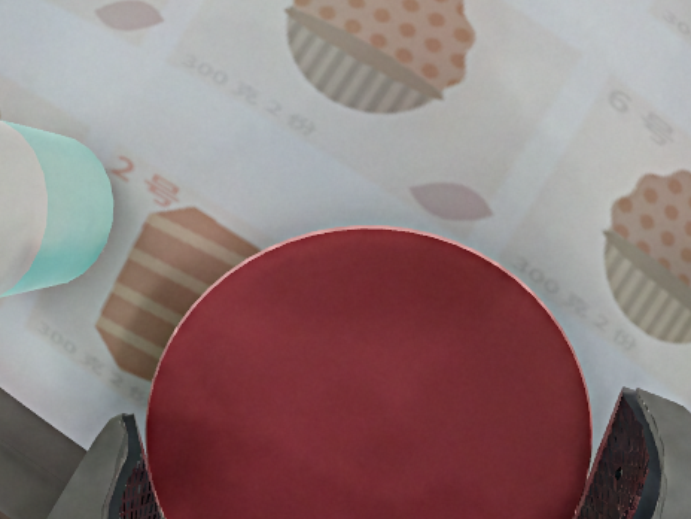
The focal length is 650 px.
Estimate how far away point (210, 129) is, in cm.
13.8
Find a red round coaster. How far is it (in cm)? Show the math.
Pixel: (420, 400)
Endpoints: (144, 433), (592, 433)
Apparent size = 592 - 144 = 448 px
Actual size: about 9.1 cm
Distance from the camera = focal length * actual size / apparent size = 650 * 9.1 / 448 = 13.2 cm
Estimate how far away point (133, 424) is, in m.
0.12
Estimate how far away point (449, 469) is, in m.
0.12
